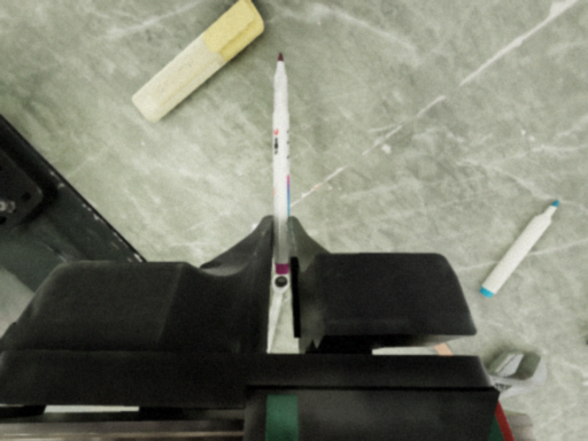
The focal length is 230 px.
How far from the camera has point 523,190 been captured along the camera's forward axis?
0.734ft

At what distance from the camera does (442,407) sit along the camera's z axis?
0.084ft

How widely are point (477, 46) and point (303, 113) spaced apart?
150 mm

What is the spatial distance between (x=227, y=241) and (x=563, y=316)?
383 mm

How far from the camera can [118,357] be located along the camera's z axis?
0.027m

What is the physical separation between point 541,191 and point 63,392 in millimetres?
333

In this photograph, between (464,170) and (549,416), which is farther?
(549,416)

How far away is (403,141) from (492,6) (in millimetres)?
116

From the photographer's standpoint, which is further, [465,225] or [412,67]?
[465,225]

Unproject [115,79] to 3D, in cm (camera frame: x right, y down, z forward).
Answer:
(-14.9, -11.7, 19.4)

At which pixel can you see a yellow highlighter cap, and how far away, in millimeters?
(219,33), 170 millimeters

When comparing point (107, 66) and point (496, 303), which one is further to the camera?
point (496, 303)

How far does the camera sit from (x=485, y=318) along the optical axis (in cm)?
26.4

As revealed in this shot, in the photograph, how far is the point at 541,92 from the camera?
20.0cm

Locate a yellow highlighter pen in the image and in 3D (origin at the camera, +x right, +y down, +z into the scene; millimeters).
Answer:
(171, 89), at (-96, -103, 183)

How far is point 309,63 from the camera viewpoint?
19.3cm

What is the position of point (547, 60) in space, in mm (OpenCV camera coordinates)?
(210, -133, 194)

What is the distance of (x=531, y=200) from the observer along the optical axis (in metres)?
0.227

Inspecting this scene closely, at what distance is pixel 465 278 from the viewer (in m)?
0.250
